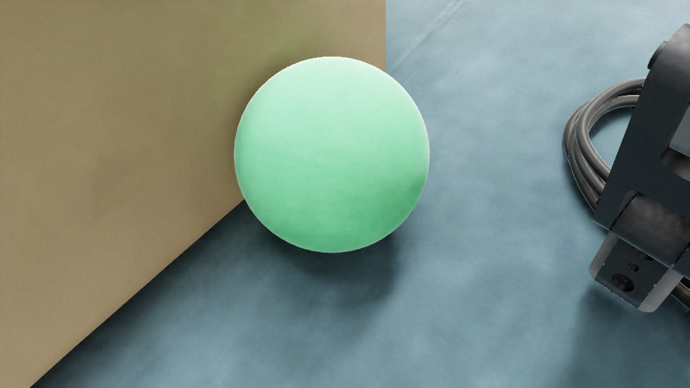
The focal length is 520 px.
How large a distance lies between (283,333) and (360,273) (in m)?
0.03

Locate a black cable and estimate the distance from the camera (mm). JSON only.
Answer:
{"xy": [592, 168], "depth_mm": 195}

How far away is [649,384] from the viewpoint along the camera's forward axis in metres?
0.15

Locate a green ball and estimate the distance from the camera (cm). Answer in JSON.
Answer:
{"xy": [341, 192], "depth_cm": 14.2}

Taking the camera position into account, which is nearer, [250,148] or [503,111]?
[250,148]

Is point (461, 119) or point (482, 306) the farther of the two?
point (461, 119)

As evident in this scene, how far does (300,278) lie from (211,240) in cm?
3.6

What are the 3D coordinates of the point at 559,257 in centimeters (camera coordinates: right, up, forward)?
(7.6, -2.2, 18.3)

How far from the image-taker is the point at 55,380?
153 mm

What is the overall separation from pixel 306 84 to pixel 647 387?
0.13 metres

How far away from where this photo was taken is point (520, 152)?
21.9 centimetres

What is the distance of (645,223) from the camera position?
11.6 centimetres

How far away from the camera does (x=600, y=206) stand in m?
0.12

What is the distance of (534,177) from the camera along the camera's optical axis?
0.687 ft

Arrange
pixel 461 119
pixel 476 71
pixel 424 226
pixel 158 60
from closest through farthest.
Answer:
pixel 158 60 < pixel 424 226 < pixel 461 119 < pixel 476 71

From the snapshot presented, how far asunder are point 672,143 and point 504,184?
0.383 ft

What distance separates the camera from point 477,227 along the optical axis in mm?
192

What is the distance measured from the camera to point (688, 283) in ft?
0.56

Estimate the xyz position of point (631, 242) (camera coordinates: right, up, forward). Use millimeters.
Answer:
(66, -11, 120)
